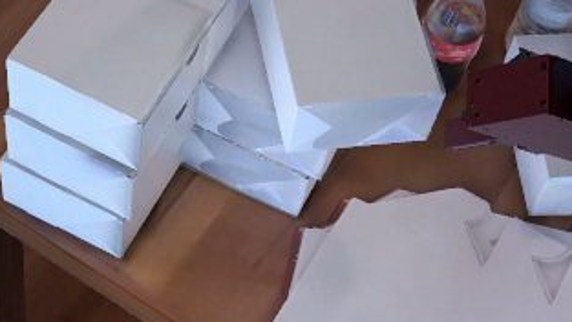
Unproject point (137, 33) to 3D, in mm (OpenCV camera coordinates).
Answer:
(-117, -100, 1010)

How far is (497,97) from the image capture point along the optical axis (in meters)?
0.91

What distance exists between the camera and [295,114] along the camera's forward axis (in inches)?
39.52

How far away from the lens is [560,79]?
2.910ft

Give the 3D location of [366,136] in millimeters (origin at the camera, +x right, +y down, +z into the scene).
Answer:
(65, -20, 1049)

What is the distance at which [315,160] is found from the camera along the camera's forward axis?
1.10m

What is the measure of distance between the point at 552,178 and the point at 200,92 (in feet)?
1.07

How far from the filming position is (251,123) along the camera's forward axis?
1097 millimetres

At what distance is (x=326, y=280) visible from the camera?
3.753 feet

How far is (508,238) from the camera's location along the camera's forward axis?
1.20 meters

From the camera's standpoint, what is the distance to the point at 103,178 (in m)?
1.04

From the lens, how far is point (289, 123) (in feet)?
3.36

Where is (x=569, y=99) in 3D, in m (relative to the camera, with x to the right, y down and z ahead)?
(0.193, -0.042, 0.891)
